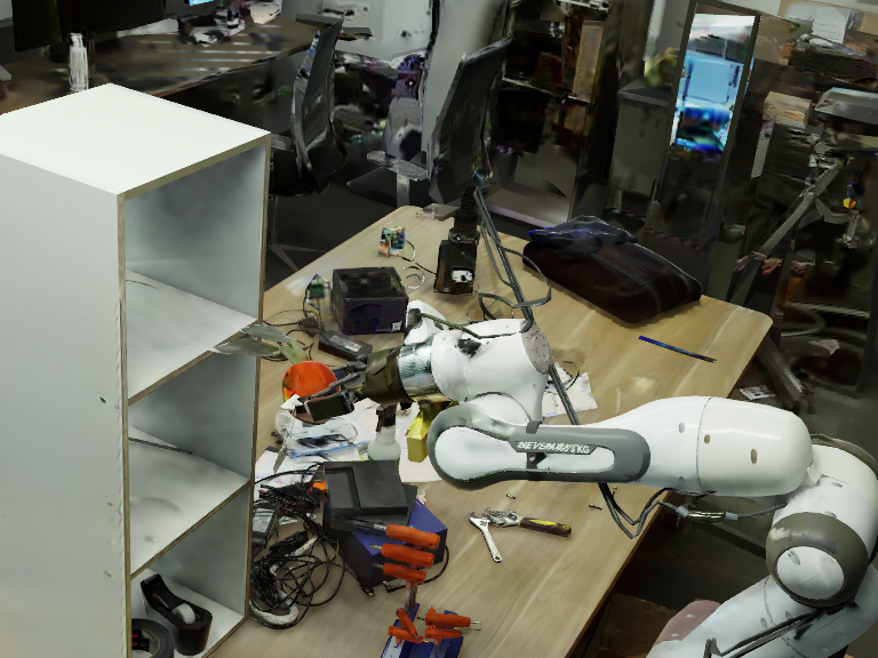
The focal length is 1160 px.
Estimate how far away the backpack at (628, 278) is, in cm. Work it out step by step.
Real size ≈ 47.6 cm
Opposite edges: (541, 229), (679, 307)
Size in pixels = √((679 - 541)² + (307 - 229)²) = 159 px
Distance from the camera = focal length · real size / size in pixels = 1160 · 47.6 / 159 = 347.3 cm
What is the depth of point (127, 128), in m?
1.571
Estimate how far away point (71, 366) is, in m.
1.534
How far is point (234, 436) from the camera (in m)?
1.875
